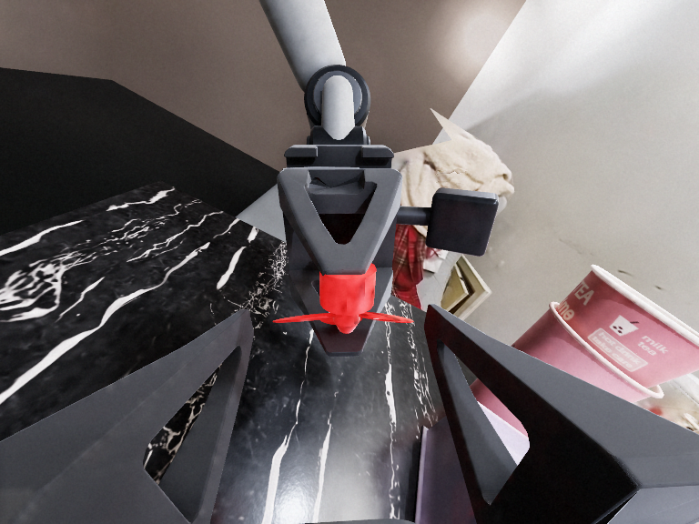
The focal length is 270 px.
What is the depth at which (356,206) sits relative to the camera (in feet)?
0.46

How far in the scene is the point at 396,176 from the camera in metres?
0.14

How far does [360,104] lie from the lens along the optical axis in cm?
25.1

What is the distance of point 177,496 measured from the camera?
76 mm

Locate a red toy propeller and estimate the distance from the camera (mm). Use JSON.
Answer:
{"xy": [345, 292], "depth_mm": 90}

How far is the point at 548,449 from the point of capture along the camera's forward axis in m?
0.05

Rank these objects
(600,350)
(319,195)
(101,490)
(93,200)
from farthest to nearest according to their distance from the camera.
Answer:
1. (93,200)
2. (600,350)
3. (319,195)
4. (101,490)

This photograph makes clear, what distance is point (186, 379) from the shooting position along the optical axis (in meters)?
0.07

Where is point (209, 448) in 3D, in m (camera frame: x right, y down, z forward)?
(-0.044, 0.058, 0.083)

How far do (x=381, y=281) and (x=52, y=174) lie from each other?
1.81 metres

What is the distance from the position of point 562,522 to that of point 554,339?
208mm

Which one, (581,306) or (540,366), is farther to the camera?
(581,306)

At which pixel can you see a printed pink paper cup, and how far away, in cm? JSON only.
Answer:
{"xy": [633, 329], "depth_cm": 17.8}

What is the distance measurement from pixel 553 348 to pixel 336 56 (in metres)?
0.32

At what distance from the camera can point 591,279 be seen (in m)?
0.21

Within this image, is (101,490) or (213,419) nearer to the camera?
(101,490)

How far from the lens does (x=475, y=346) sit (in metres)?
0.08

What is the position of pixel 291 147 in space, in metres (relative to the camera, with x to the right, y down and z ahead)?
(-0.033, -0.065, 0.153)

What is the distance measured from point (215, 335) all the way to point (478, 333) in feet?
0.27
